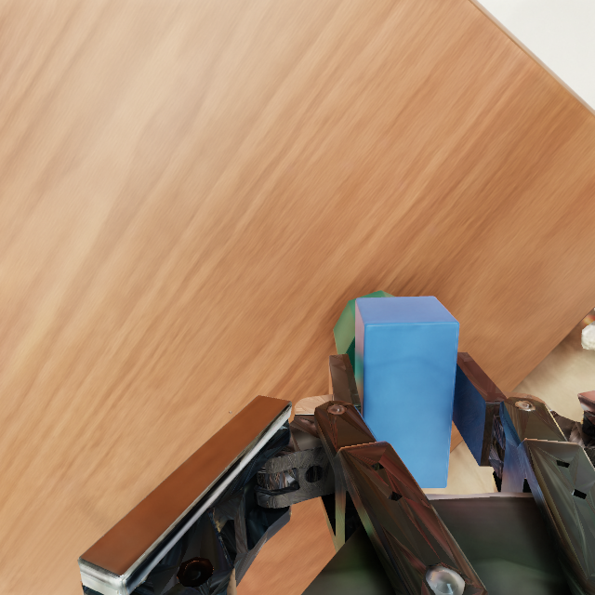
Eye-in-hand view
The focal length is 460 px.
Query: Work out whether pixel (x=33, y=284) or pixel (x=404, y=36) is the more distant one.
Result: Pixel (x=33, y=284)
Query: Is pixel (x=321, y=453) further back in the scene than pixel (x=396, y=50)? Yes or no?
Result: No
Query: Between pixel (x=377, y=317) and pixel (x=33, y=284), what's the distance?
Result: Approx. 6 inches
Query: How far does pixel (x=324, y=195) sit from pixel (x=301, y=14)?
Result: Approx. 3 inches
Query: how far away is pixel (x=324, y=195) from the camera in this shot
Result: Approx. 8 inches
Query: What's the distance from my viewpoint to pixel (x=377, y=317)?
Result: Approx. 6 inches
Query: What's the depth of pixel (x=301, y=14) in this frame?
Result: Approx. 7 inches
